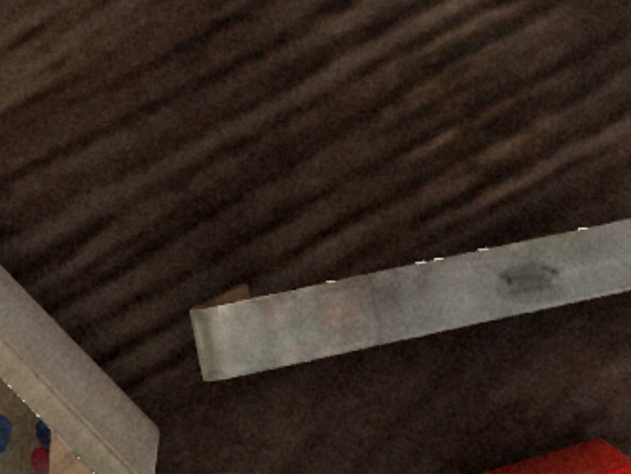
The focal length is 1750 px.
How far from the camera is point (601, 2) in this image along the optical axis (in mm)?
337

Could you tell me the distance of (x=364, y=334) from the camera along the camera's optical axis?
0.296m

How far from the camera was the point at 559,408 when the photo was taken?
34.0 cm

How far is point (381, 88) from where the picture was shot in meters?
0.335

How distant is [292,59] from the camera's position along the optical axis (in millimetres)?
334

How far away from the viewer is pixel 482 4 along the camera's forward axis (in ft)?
1.102

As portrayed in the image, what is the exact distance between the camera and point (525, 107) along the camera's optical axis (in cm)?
33.7

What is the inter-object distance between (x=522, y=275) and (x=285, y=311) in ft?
0.137

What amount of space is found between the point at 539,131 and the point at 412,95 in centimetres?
2.5

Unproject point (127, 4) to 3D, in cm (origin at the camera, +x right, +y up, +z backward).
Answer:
(-3.6, 4.4, -33.2)

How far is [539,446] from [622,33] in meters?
0.081

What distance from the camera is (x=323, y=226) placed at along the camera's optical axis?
33.6 cm

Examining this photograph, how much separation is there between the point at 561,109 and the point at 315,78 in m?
0.048

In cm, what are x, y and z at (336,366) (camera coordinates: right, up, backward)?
(0.4, -2.5, -33.7)

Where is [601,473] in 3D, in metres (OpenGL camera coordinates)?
(0.050, -0.041, -0.311)

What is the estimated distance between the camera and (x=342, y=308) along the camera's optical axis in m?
0.295
